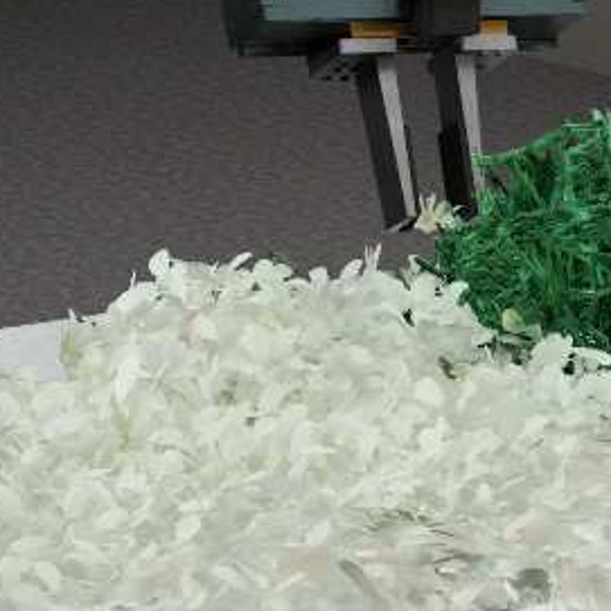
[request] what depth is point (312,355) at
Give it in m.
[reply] around 1.30 meters
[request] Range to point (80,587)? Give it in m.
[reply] around 1.11 meters
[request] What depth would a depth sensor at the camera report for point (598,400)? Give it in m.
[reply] around 1.18 meters
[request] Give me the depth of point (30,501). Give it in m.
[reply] around 1.21 meters
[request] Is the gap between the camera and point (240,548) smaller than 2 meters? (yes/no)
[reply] yes
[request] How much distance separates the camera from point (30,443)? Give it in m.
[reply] around 1.25 meters
